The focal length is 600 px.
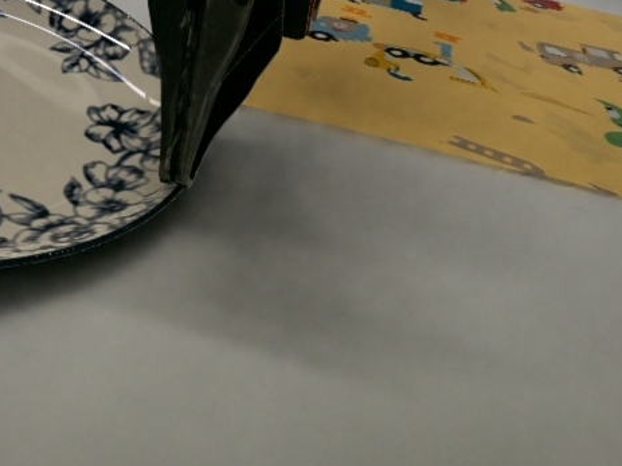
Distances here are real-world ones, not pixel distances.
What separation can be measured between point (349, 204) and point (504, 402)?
0.362ft

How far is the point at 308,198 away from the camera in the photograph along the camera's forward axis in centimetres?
27.4

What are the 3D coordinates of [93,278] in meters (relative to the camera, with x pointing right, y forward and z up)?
(-0.078, 0.210, -0.016)

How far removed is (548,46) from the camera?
499 mm

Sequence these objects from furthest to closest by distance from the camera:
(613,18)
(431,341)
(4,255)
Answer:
(613,18) → (431,341) → (4,255)

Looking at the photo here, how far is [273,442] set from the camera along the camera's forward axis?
17.5 centimetres

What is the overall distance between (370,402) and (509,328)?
0.07 meters

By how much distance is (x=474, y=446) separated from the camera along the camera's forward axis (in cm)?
18.8

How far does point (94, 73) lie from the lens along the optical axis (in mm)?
299

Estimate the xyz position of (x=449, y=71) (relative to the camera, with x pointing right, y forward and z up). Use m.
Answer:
(0.095, 0.419, 0.111)

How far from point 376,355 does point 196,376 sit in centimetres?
6.3

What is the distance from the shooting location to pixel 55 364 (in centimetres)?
18.0

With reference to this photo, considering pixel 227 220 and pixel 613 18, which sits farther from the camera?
pixel 613 18

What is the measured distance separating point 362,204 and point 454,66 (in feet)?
0.65

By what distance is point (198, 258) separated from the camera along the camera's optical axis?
0.23m

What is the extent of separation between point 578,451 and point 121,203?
7.31 inches

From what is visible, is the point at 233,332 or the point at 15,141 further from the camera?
the point at 15,141

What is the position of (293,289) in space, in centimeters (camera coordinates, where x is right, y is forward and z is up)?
(-0.7, 22.6, -2.1)

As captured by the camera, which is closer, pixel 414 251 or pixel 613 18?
pixel 414 251

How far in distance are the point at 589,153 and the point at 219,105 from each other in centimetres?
22.9

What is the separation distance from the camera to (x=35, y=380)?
17.5 centimetres

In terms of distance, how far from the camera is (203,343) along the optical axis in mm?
198

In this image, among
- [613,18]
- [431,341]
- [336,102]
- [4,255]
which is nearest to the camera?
[4,255]
